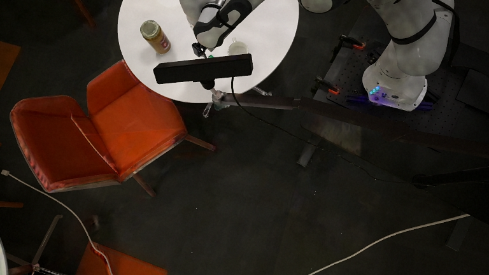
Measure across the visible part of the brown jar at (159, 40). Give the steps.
Real span ≈ 8.5 cm
Opposite edges: (151, 47), (166, 35)
Span in the image = √((166 - 151)² + (47 - 35)²) = 19 px
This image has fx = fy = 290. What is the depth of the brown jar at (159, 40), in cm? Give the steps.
Distance from the camera = focal length × real span / span in the image = 290 × 8.5 / 19 = 129.7 cm
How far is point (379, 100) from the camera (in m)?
1.07
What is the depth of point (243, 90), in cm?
134.0
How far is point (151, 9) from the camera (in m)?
1.49
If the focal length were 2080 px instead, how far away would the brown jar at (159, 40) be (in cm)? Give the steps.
Distance from the camera = focal length × real span / span in the image = 2080 × 8.5 / 19 = 930.5 cm
